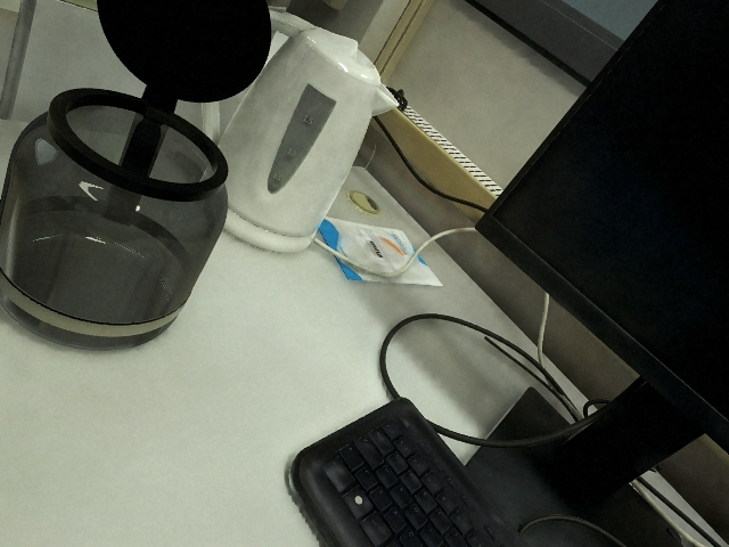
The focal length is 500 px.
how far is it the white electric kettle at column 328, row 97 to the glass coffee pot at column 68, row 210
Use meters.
0.292

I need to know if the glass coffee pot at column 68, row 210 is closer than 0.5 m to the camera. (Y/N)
Y

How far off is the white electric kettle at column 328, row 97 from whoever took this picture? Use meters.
0.514

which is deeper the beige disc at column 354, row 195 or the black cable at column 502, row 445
beige disc

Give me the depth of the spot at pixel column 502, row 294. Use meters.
0.885

